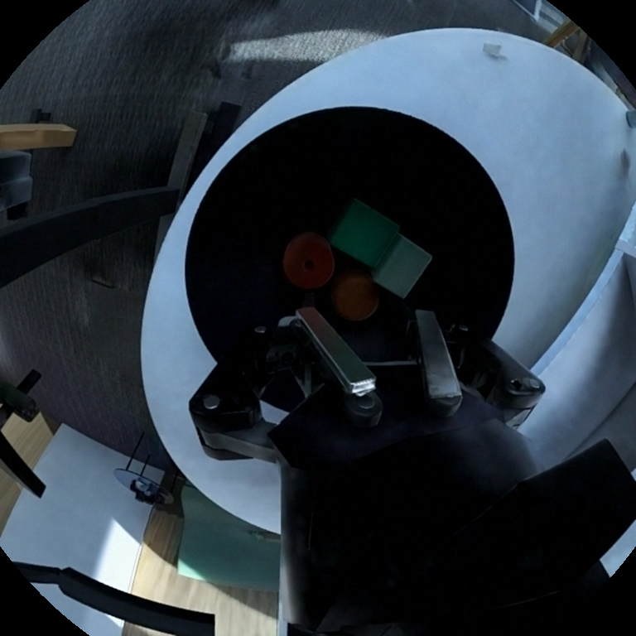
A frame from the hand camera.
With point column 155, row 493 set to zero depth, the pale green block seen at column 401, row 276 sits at -43.9 in.
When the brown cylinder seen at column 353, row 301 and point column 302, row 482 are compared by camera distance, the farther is the brown cylinder seen at column 353, row 301.
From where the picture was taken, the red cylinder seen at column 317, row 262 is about 6.0 in away.
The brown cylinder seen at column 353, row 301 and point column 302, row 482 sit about 5.0 in from each other.
